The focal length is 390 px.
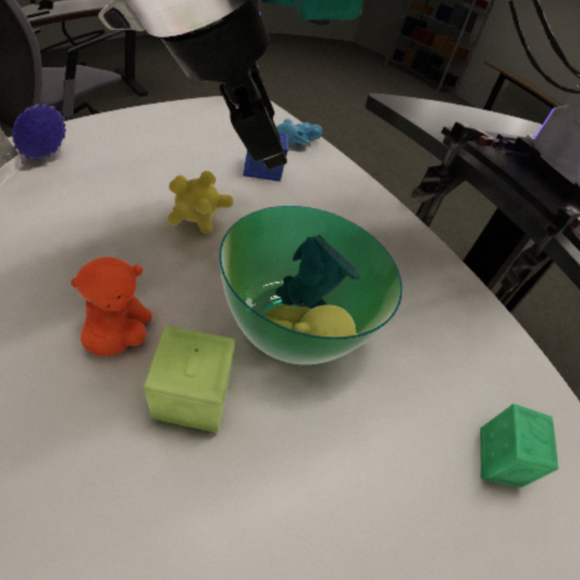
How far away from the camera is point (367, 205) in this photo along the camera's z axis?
0.550 meters

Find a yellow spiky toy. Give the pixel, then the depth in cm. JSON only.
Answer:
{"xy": [196, 195], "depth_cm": 40.1}

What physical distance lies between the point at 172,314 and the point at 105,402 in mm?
105

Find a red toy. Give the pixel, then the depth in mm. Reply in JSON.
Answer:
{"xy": [100, 287], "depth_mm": 271}

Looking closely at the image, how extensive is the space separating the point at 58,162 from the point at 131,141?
0.400 ft

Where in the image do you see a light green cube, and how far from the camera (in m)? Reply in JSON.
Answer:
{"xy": [196, 367], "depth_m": 0.258}

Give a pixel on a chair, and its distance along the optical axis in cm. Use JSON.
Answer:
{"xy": [14, 90], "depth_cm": 121.1}

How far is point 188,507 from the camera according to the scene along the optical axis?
0.238 m

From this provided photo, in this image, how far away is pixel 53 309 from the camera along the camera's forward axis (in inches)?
12.83

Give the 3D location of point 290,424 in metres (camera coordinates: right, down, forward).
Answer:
(0.000, 0.108, 0.300)

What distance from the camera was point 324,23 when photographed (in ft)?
0.770

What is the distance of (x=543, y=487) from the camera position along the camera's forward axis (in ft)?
0.983

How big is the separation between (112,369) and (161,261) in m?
0.136

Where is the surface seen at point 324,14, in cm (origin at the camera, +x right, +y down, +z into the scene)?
(2.4, -18.3, 21.4)

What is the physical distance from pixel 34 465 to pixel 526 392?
491 mm

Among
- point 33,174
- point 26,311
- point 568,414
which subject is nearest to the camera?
point 26,311

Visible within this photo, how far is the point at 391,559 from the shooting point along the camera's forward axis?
23.6 centimetres

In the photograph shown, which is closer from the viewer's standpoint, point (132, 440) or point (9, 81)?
point (132, 440)

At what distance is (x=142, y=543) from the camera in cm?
21.2

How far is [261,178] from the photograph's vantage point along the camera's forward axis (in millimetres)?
539

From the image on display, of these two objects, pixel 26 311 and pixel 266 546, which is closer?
pixel 266 546
